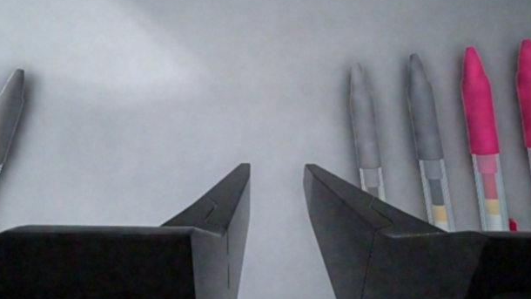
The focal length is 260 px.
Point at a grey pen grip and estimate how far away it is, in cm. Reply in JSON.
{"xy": [429, 131], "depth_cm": 13.3}
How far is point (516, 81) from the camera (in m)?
0.140
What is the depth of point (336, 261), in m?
0.074
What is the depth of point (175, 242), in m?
0.033
